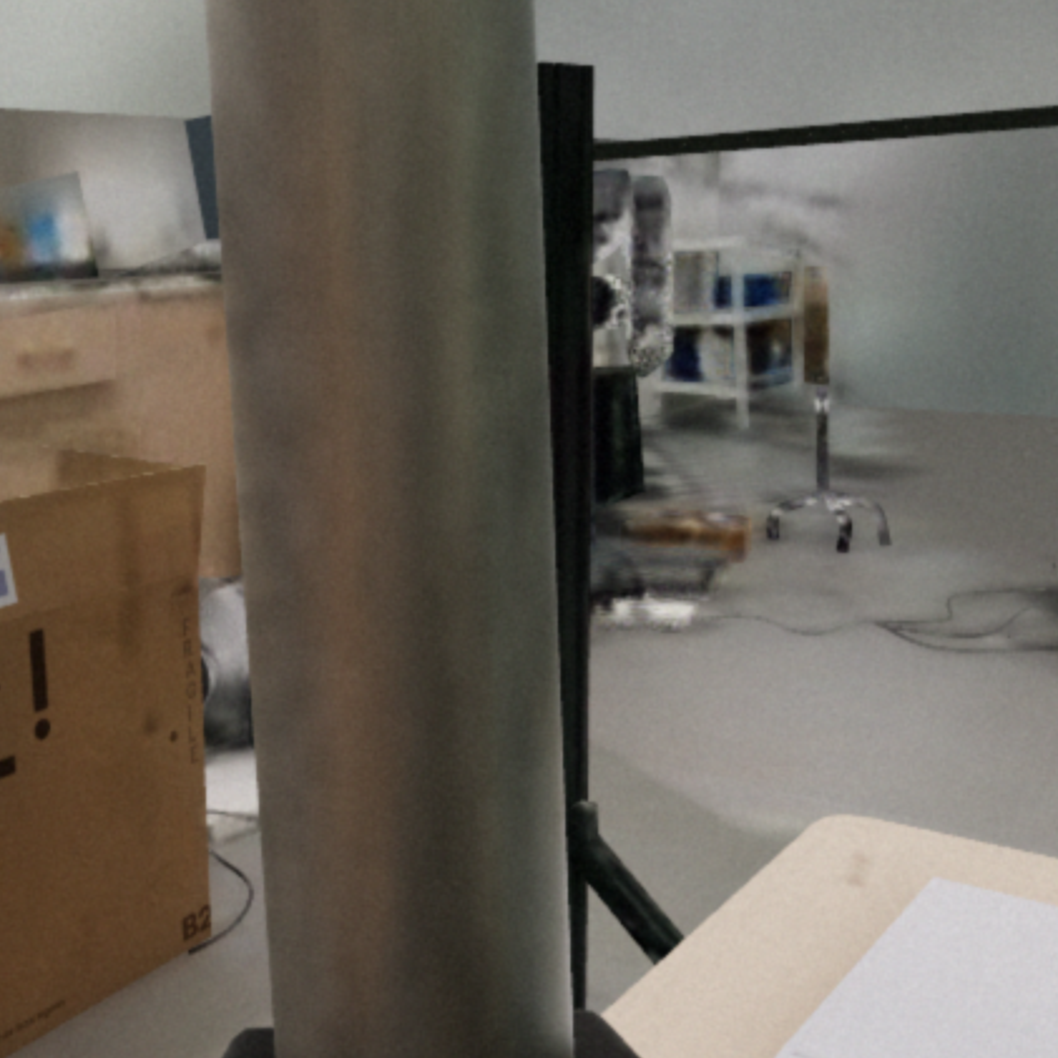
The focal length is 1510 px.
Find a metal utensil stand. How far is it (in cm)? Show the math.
Pixel: (468, 948)
Opposite edges: (236, 472), (552, 461)
Span in the image = sqrt((552 - 236)^2 + (472 - 461)^2) = 316 px
Real span: about 1.7 cm
Distance from the camera = focal length * real span / span in the image = 1510 * 1.7 / 316 = 8.1 cm
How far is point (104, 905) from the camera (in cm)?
191.1
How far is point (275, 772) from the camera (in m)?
0.084
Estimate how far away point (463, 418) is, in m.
0.077
